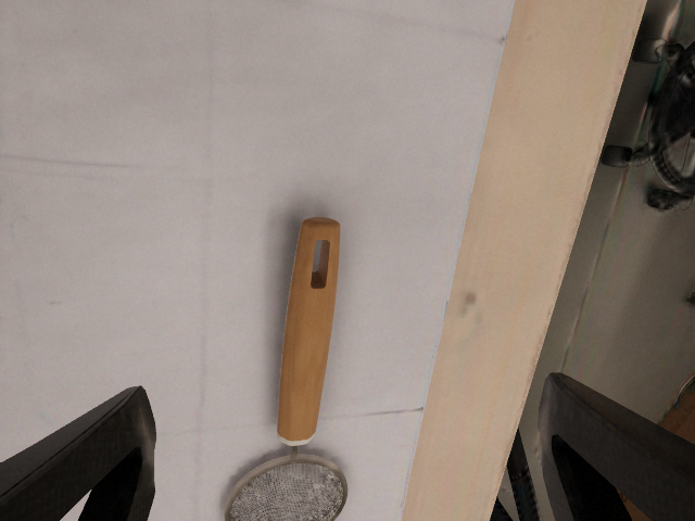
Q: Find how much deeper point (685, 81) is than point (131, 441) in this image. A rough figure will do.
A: 81 centimeters
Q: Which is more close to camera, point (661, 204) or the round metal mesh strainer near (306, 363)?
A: the round metal mesh strainer near (306, 363)
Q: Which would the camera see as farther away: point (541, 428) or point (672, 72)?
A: point (672, 72)
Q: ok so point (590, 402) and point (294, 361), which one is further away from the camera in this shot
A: point (294, 361)
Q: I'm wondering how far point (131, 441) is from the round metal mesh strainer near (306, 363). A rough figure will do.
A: 14 centimeters
